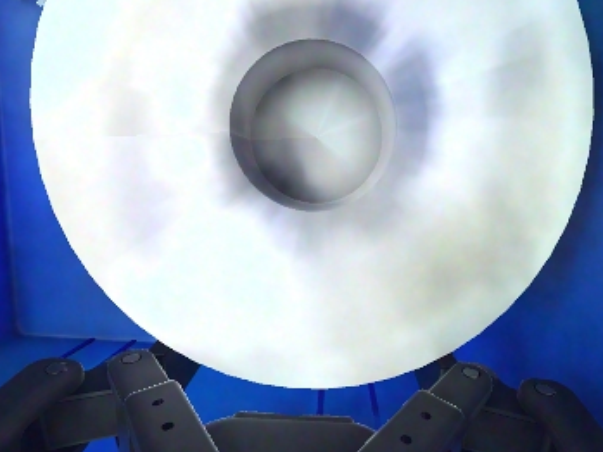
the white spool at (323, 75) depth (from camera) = 12 centimeters.
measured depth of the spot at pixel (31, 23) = 25 centimeters.
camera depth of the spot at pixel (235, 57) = 10 centimeters.
